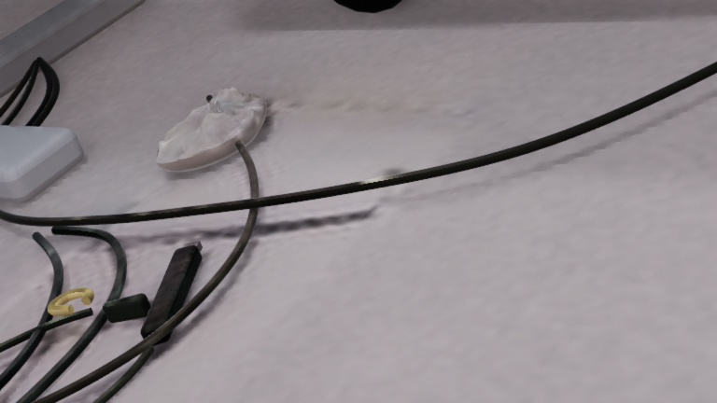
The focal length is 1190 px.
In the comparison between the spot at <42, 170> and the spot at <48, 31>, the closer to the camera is the spot at <42, 170>.
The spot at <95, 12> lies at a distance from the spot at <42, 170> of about 0.351 metres.
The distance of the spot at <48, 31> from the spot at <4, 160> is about 0.301 metres.
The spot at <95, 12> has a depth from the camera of 1.179 metres.
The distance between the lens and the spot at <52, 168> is 0.877 metres.
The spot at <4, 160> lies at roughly 0.871 metres from the camera.
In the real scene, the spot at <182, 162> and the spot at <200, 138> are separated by 0.021 metres, point to point.
